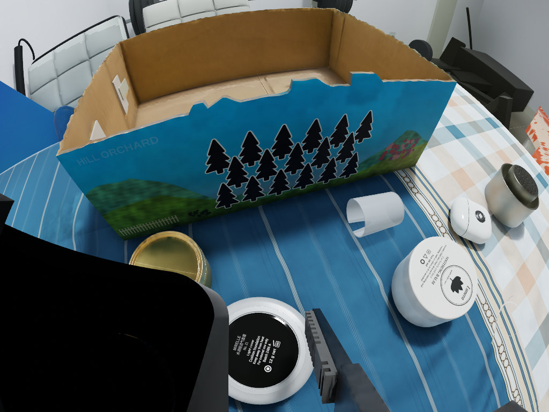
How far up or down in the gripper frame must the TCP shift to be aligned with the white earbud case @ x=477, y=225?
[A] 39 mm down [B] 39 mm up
B
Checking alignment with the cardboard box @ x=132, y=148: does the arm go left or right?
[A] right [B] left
B
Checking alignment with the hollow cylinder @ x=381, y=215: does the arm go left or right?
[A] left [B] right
B
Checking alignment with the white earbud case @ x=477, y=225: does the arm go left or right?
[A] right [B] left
A
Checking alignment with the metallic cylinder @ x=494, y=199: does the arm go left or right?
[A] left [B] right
B
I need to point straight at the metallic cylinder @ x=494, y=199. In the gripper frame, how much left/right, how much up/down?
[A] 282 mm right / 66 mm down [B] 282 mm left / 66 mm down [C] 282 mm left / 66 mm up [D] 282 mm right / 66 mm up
D
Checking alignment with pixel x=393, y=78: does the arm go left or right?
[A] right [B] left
A
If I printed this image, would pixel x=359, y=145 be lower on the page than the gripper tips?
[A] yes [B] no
B
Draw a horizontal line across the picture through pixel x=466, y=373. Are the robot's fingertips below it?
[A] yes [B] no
B
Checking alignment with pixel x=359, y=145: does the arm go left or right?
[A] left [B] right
B
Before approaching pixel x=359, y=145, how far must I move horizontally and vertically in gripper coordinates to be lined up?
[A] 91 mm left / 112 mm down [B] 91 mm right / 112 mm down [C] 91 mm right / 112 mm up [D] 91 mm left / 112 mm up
C
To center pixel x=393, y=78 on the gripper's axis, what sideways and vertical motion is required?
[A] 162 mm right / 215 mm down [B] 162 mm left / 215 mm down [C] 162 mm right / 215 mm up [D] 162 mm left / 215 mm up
C
